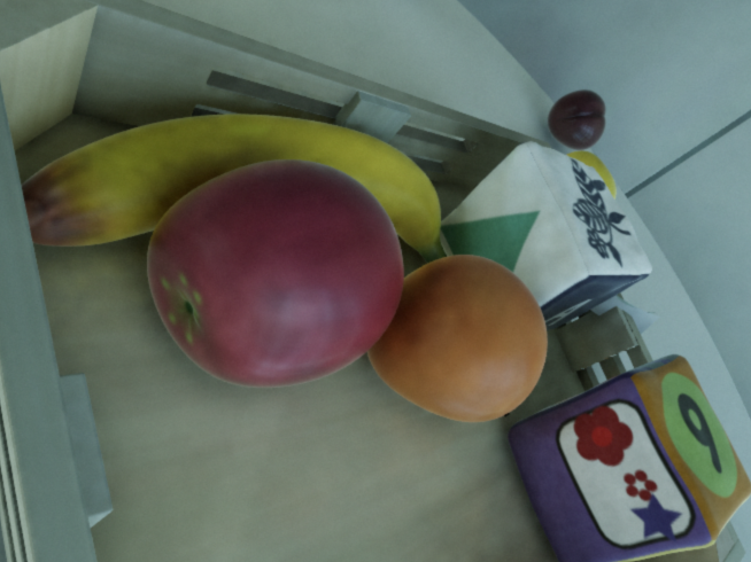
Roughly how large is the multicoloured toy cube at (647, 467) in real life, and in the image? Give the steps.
Physical span: about 10.4 cm
Opposite edges: (537, 518), (725, 432)
Span in pixels = sqrt((725 - 537)^2 + (518 - 432)^2) = 207 px
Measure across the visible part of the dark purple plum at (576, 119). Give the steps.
Physical span: about 5.5 cm
Opposite edges: (548, 119), (606, 119)
Span in pixels = 606 - 548 = 58 px
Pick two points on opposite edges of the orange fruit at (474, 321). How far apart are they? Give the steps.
Physical span: about 6.4 cm
Opposite edges: (430, 411), (502, 266)
Span in pixels = sqrt((502 - 430)^2 + (411 - 266)^2) = 162 px
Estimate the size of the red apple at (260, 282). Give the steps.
Physical span: about 7.7 cm
Opposite edges: (166, 329), (389, 218)
Span in pixels = sqrt((389 - 166)^2 + (329 - 218)^2) = 249 px
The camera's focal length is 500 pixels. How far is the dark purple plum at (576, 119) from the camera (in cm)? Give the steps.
Depth = focal length * physical span / span in pixels = 500 * 5.5 / 58 = 47.4 cm
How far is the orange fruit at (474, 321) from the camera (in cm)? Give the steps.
Depth = focal length * physical span / span in pixels = 500 * 6.4 / 162 = 19.8 cm
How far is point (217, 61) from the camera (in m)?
0.18
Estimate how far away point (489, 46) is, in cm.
49.6
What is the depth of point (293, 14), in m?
0.30
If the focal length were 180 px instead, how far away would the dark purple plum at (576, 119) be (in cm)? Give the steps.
Depth = focal length * physical span / span in pixels = 180 * 5.5 / 58 = 17.1 cm
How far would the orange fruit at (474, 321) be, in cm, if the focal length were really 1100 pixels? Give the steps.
Depth = focal length * physical span / span in pixels = 1100 * 6.4 / 162 = 43.5 cm
